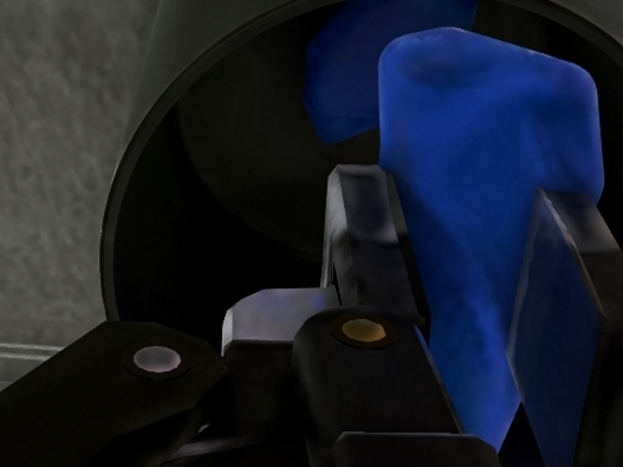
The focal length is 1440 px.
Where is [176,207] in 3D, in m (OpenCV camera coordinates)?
(-0.024, -0.005, 0.252)

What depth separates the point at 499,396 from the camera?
177 millimetres

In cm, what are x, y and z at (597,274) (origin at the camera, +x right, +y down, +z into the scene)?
(2.8, 0.4, 14.5)

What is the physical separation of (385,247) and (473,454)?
4.8cm

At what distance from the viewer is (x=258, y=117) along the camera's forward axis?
0.860 feet

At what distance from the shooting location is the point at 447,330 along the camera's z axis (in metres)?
0.173

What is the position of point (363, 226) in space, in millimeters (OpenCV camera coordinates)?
(5, -1, 151)

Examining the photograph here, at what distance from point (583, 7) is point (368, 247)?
6.2 cm

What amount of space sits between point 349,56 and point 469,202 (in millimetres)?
63

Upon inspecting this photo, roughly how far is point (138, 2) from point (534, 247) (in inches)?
5.75

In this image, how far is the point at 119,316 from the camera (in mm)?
199

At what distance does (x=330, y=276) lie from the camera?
155 millimetres

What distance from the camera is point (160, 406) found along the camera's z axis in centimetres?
11.4

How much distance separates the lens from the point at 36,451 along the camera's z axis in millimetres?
106

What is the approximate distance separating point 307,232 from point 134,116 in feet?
0.259

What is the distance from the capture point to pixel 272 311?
139 mm

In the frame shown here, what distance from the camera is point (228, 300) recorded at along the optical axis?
249 millimetres

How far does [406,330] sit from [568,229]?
1.34 inches
